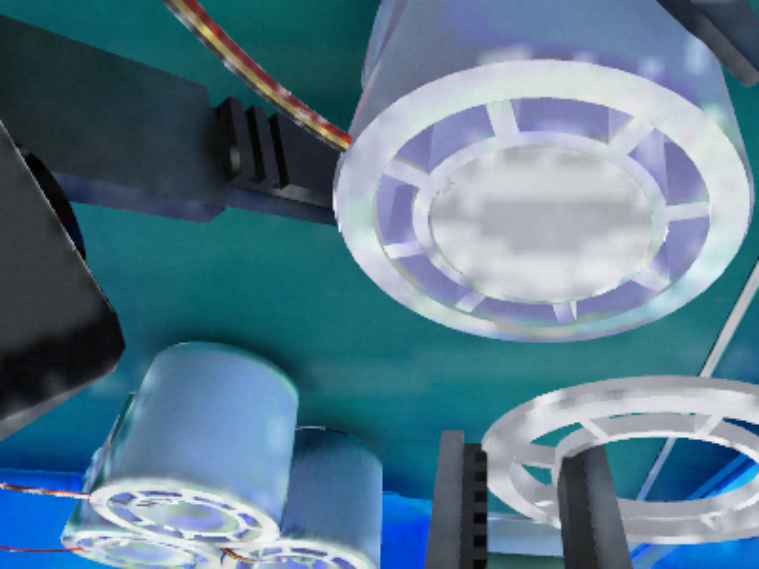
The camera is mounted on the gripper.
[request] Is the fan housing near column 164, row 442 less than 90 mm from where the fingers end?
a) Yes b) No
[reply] b)
